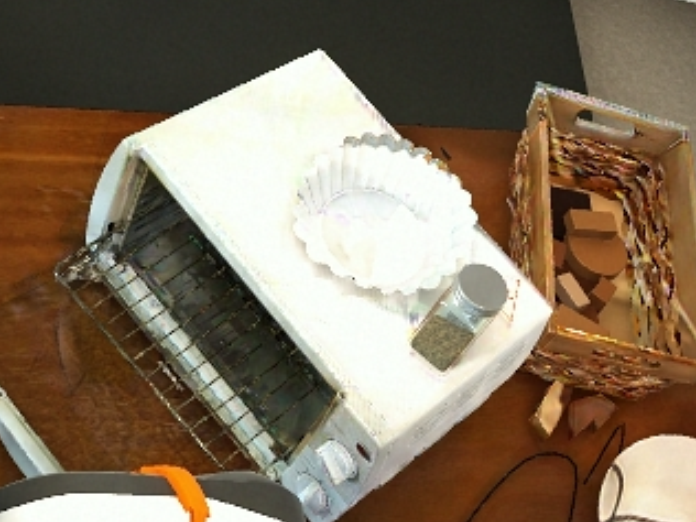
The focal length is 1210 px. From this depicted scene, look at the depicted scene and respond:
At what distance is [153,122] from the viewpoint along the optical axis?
1.303 metres

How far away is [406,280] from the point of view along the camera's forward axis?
3.405 feet

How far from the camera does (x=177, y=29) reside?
2399 millimetres

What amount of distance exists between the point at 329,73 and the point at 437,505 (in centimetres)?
42.5

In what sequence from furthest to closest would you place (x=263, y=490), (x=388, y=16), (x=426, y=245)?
(x=388, y=16)
(x=426, y=245)
(x=263, y=490)

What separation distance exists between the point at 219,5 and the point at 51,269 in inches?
55.20

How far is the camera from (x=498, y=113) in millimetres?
2568

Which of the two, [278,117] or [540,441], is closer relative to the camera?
[278,117]

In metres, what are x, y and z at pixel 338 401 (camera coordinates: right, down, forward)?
(-0.008, 0.112, 0.964)

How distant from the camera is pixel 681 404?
4.363 feet

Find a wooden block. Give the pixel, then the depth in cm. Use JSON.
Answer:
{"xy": [582, 408], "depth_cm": 126.7}

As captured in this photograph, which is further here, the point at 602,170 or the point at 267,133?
the point at 602,170

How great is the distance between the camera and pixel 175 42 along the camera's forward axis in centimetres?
237.9

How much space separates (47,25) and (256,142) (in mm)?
1367

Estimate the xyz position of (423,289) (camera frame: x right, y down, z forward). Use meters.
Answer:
(0.065, 0.025, 1.041)

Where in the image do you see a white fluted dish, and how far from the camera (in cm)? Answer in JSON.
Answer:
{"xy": [435, 230], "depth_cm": 106.8}

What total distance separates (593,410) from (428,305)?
0.326 m

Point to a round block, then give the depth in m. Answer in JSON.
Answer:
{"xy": [595, 252], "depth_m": 1.332}

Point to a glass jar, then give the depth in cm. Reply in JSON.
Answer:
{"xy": [448, 335], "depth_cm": 95.8}

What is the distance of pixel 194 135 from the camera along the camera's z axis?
3.440ft

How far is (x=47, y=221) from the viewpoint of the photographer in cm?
119.7
